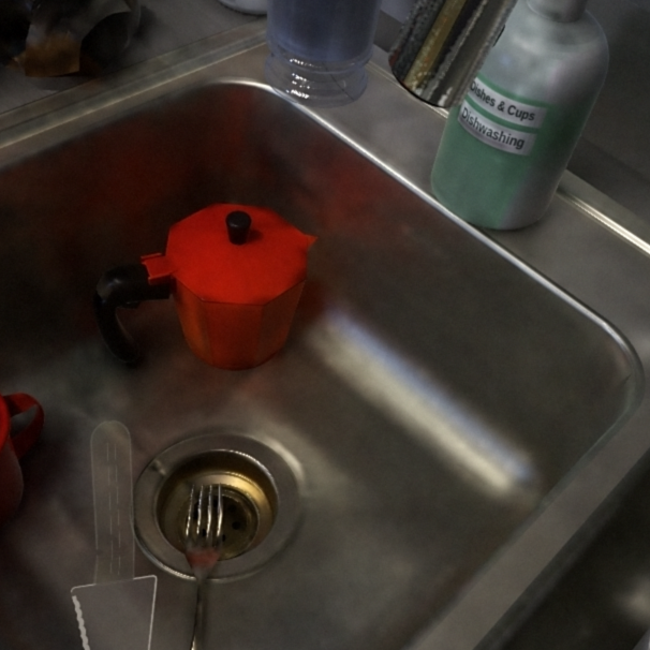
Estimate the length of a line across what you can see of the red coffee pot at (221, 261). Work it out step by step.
Real size ≈ 13.7 cm
Opposite edges: (101, 277), (301, 293)
Apparent size = √((301 - 101)² + (293 - 277)²) = 201 px
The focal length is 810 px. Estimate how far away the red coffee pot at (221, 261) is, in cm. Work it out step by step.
Distance from the camera = focal length × real size / apparent size = 810 × 13.7 / 201 = 55.2 cm
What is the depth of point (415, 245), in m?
0.554
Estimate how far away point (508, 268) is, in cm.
50.7
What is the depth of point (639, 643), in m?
0.461
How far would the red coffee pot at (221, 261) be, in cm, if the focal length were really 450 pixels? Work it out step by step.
Distance from the camera = focal length × real size / apparent size = 450 × 13.7 / 201 = 30.7 cm
